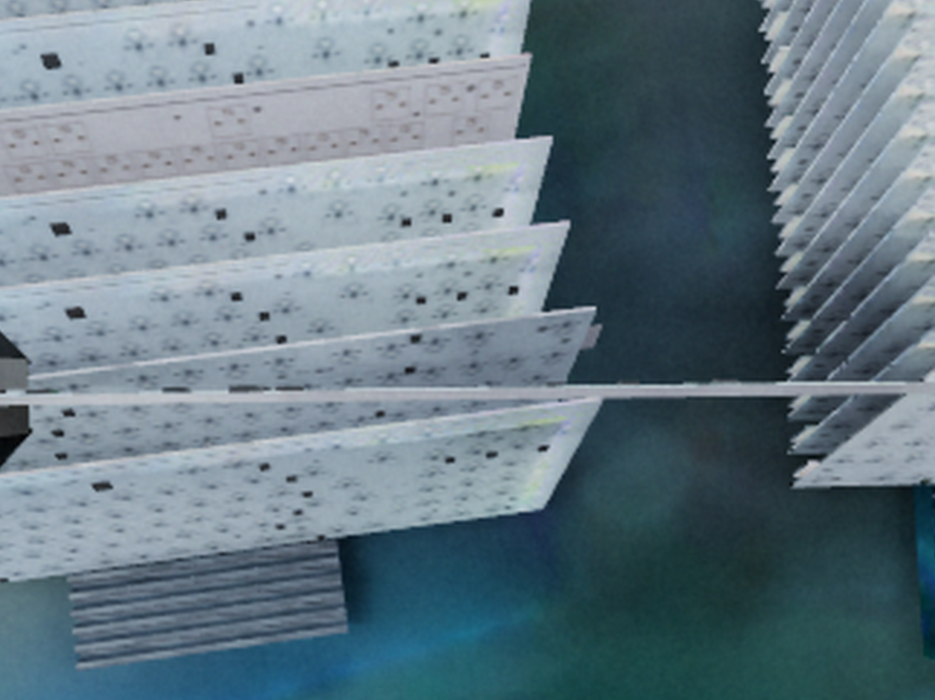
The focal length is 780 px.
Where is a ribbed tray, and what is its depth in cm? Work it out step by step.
Position in the image: (227, 603)
Endpoints: (78, 621), (340, 585)
Size in the image = sqrt((340 - 78)**2 + (621 - 585)**2) = 264 px
Physical size ~ 14.4 cm
Depth = focal length * physical size / size in the image = 780 * 14.4 / 264 = 42.5 cm
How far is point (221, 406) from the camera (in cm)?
35.2
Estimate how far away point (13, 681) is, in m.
0.433
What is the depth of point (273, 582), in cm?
41.9
